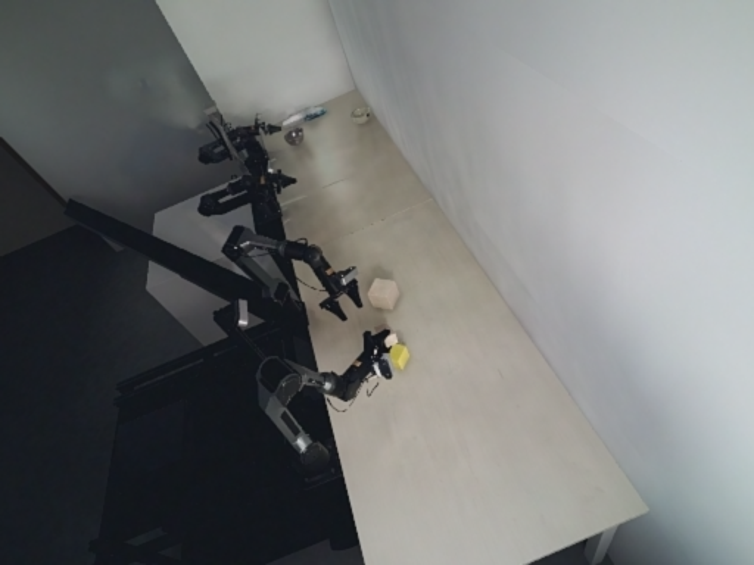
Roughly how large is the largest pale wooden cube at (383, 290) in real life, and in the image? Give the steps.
Real size ≈ 10.4 cm
Opposite edges: (381, 307), (386, 279)
Size in pixels = √((386 − 381)² + (307 − 279)²) = 28 px
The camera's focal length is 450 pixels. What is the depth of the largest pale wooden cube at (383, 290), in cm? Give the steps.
Depth = focal length × real size ÷ size in pixels = 450 × 10.4 ÷ 28 = 167.1 cm
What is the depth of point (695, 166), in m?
0.502
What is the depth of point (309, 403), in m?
2.093
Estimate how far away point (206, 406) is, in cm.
163.0
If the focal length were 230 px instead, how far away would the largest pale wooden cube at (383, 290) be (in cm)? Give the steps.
Depth = focal length × real size ÷ size in pixels = 230 × 10.4 ÷ 28 = 85.4 cm
